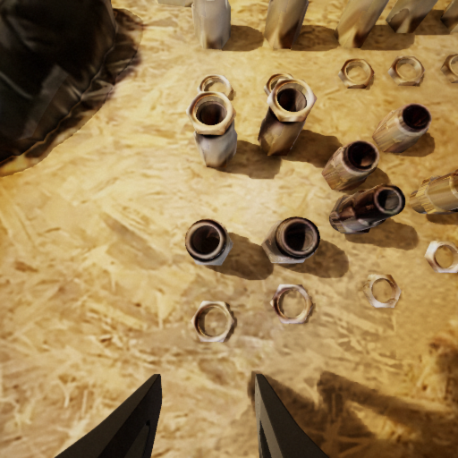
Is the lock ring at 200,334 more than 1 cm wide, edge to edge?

Yes.

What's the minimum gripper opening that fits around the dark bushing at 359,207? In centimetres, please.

Around 2.3 cm.

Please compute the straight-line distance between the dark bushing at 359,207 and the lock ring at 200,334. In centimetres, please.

Around 12.5 cm.

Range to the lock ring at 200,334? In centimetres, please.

Around 15.2 cm.

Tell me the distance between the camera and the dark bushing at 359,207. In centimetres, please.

Around 13.2 cm.

